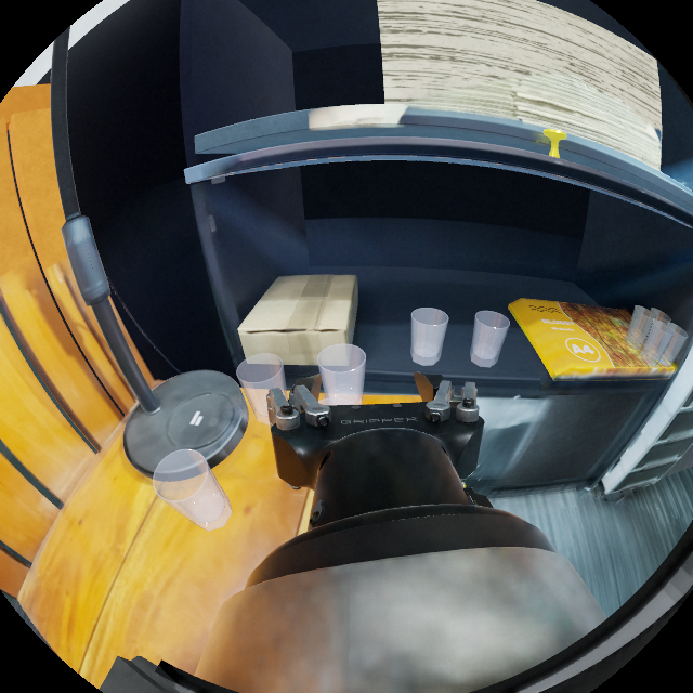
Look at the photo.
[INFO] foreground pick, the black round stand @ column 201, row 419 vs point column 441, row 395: point column 441, row 395
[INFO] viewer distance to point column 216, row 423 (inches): 11.2
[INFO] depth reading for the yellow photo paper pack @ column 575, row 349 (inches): 14.4
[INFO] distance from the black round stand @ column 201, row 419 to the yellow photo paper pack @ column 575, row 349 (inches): 21.1
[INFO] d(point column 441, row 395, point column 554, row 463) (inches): 23.8
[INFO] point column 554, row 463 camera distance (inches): 19.5
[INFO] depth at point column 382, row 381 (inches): 16.4
